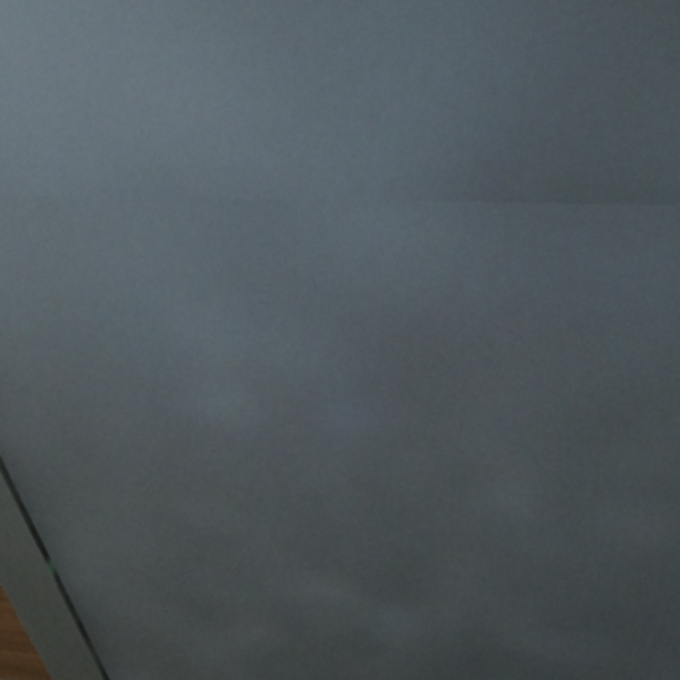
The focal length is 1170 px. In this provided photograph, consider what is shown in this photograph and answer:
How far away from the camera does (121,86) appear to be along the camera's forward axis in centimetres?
146.4

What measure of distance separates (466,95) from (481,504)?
2.346ft

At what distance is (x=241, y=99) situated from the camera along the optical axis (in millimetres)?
1430

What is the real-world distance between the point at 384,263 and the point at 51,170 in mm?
465

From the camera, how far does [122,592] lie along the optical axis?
7.325ft

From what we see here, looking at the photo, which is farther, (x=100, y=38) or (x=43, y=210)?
(x=43, y=210)

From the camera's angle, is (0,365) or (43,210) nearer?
(43,210)

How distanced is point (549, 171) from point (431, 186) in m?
0.148

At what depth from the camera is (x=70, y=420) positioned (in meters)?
1.932

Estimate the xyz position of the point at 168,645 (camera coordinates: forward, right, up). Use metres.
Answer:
(2.320, -0.332, -0.595)

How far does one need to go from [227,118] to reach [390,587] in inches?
36.24

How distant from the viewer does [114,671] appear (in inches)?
95.99

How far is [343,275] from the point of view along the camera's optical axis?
1.576m

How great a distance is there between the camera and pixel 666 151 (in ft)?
4.353

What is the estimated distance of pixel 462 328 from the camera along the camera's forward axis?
158.5 cm

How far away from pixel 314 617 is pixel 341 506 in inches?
12.90

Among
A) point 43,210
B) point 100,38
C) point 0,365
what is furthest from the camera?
point 0,365

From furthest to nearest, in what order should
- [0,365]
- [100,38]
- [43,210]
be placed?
[0,365], [43,210], [100,38]

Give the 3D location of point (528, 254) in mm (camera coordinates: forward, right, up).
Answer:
(1474, 239, 108)

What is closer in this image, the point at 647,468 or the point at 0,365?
the point at 647,468

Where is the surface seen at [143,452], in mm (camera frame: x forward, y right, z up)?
(1939, -320, -183)

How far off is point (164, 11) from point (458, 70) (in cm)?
35.4

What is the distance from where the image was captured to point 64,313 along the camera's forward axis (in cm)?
176.5
